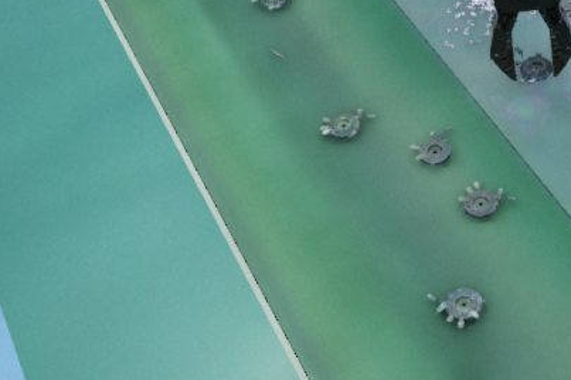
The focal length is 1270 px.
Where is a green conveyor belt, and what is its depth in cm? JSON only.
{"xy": [335, 244], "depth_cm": 151.6}
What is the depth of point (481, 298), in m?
1.426
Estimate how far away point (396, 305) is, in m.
1.443
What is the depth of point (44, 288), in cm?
151.8
